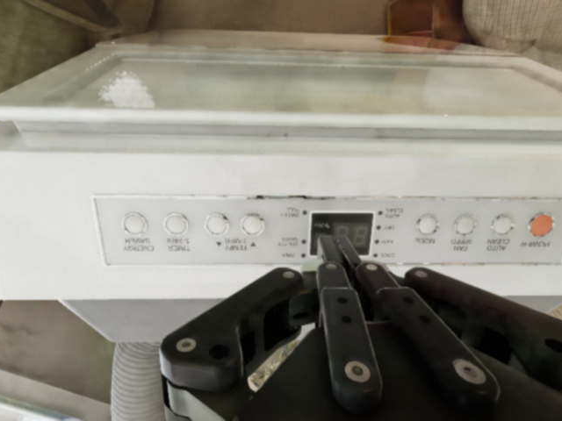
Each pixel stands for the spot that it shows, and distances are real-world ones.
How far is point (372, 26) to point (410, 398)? 97.2 cm
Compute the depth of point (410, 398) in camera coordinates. 6.8 cm
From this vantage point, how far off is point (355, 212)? 19.0 cm
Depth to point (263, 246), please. 19.6 cm
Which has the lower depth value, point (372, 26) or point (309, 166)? point (309, 166)
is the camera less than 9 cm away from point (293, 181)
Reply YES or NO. NO
